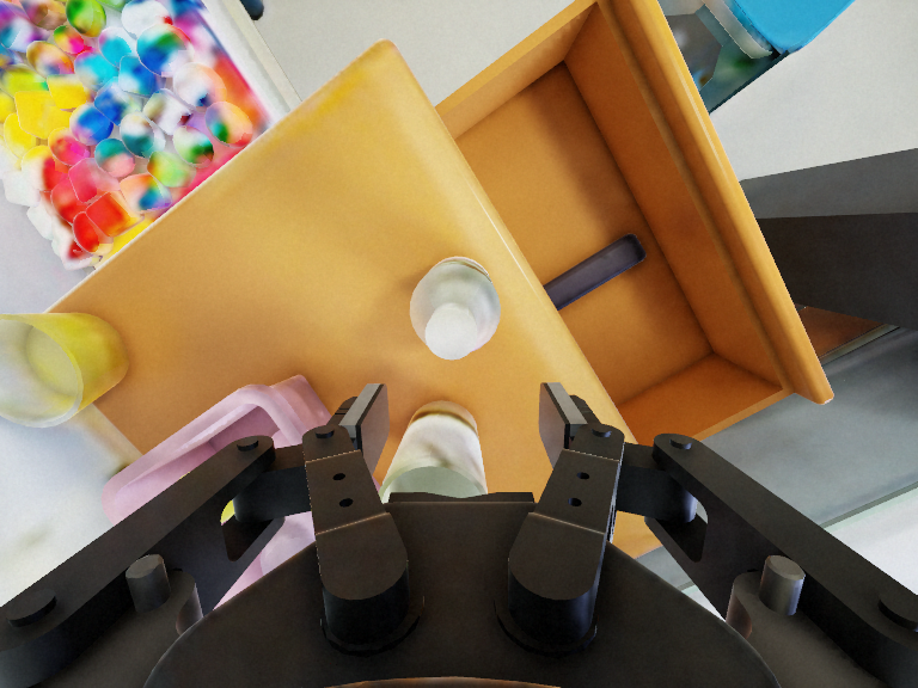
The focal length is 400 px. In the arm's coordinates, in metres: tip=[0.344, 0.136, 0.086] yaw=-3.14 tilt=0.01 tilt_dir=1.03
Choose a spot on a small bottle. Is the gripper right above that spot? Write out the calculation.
Small bottle: at (460, 302)
Where the gripper would land: (465, 348)
Gap right in the image ≈ -0.002 m
Gap up in the image ≈ 0.029 m
Image right, in the arm's axes = (cos(yaw), sin(yaw)) = (cos(-3.14), sin(-3.14)) = (-1.000, -0.002)
Image up, in the arm's axes = (-sin(yaw), cos(yaw)) = (0.002, -1.000)
Move = gap right × image right + gap up × image up = -0.002 × (-1.000, -0.002) + 0.029 × (0.002, -1.000) = (0.002, -0.029) m
Goal = tip + move = (0.344, 0.136) + (0.002, -0.029) = (0.346, 0.107) m
Distance to move = √(0.002² + (-0.029)²) = 0.029 m
Lined up (within 0.02 m)? 0.029 ≥ 0.02, so no
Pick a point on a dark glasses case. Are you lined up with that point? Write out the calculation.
Dark glasses case: at (618, 257)
Where the gripper would land: (465, 348)
Gap right in the image ≈ 0.186 m
Gap up in the image ≈ 0.032 m
Image right, in the arm's axes = (cos(yaw), sin(yaw)) = (cos(-3.14), sin(-3.14)) = (-1.000, -0.002)
Image up, in the arm's axes = (-sin(yaw), cos(yaw)) = (0.002, -1.000)
Move = gap right × image right + gap up × image up = 0.186 × (-1.000, -0.002) + 0.032 × (0.002, -1.000) = (-0.186, -0.032) m
Goal = tip + move = (0.344, 0.136) + (-0.186, -0.032) = (0.158, 0.104) m
Distance to move = √((-0.186)² + (-0.032)²) = 0.189 m
Lined up (within 0.02 m)? 0.189 ≥ 0.02, so no
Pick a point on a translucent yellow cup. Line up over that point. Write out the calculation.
Translucent yellow cup: at (40, 345)
Where the gripper would land: (465, 348)
Gap right in the image ≈ -0.362 m
Gap up in the image ≈ -0.024 m
Image right, in the arm's axes = (cos(yaw), sin(yaw)) = (cos(-3.14), sin(-3.14)) = (-1.000, -0.002)
Image up, in the arm's axes = (-sin(yaw), cos(yaw)) = (0.002, -1.000)
Move = gap right × image right + gap up × image up = -0.362 × (-1.000, -0.002) + (-0.024) × (0.002, -1.000) = (0.362, 0.025) m
Goal = tip + move = (0.344, 0.136) + (0.362, 0.025) = (0.706, 0.161) m
Distance to move = √(0.362² + 0.025²) = 0.363 m
Lined up before moving (within 0.02 m)? 0.363 ≥ 0.02, so no
